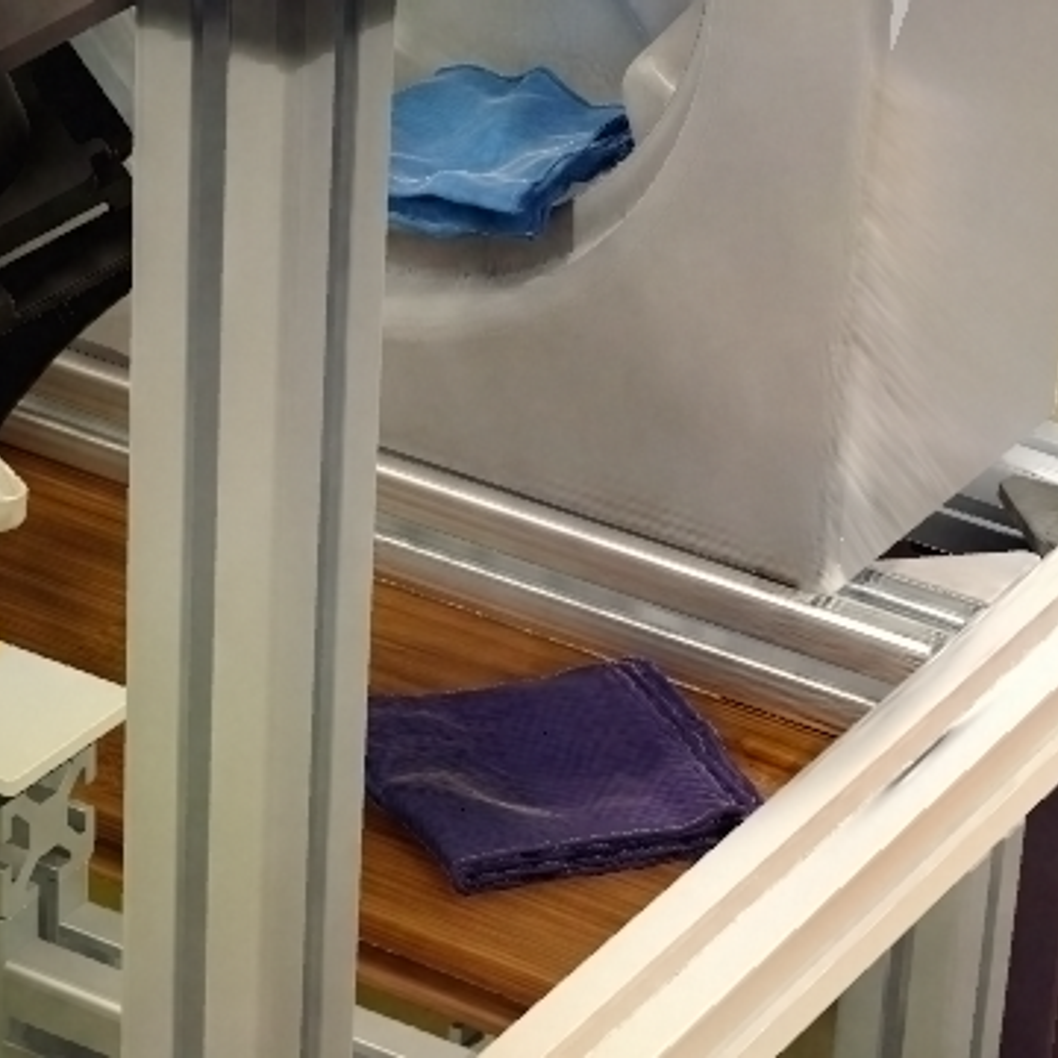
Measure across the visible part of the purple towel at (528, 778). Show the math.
True size ≈ 11.0 cm
Edge pixels: (373, 801), (725, 749)
Size in the image = sqrt((725 - 373)^2 + (801 - 749)^2) = 356 px
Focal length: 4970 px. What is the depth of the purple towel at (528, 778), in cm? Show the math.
Distance = focal length * true size / size in the image = 4970 * 11.0 / 356 = 153.6 cm
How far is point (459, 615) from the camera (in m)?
1.542
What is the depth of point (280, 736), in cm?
104.9
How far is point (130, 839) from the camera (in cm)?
107.8
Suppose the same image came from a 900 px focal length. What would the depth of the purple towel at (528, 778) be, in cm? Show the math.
Distance = focal length * true size / size in the image = 900 * 11.0 / 356 = 27.8 cm
